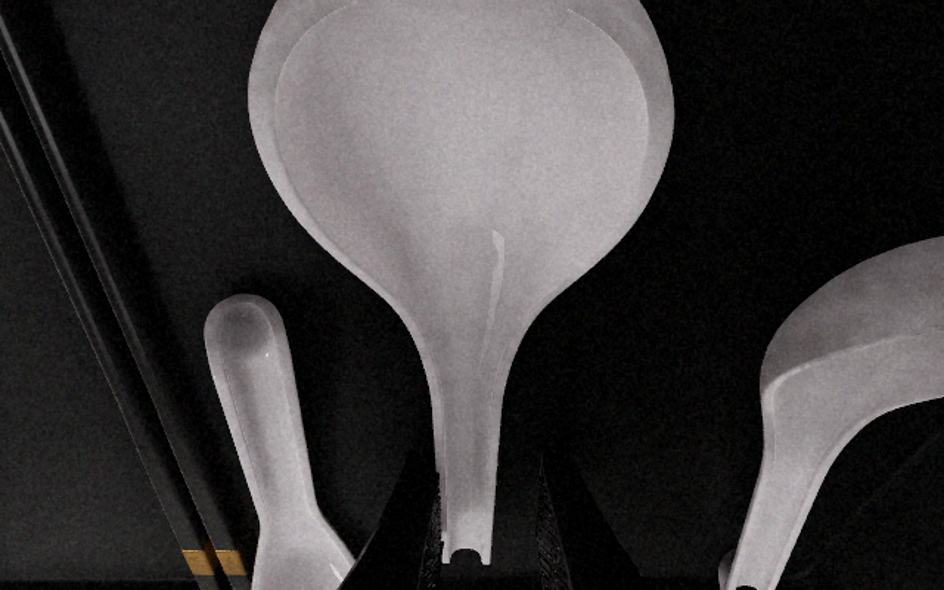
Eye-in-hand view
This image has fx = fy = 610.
required lateral move for the point at (30,536) = left
required lateral move for the point at (167,543) = left
required lateral move for the point at (840,573) = right
gripper advance to level with the point at (30,536) = 2 cm
